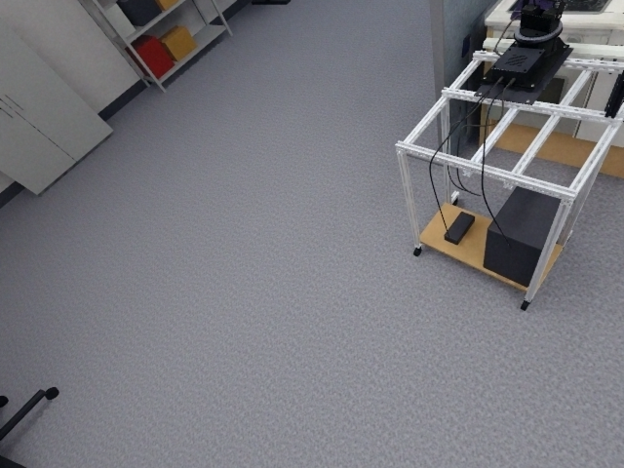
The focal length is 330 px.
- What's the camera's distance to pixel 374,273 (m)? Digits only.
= 1.50
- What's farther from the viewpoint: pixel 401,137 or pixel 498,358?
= pixel 401,137
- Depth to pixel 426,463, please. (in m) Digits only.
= 1.07
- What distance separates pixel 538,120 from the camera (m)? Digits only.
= 1.35
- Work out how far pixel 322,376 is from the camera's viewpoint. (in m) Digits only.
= 1.33
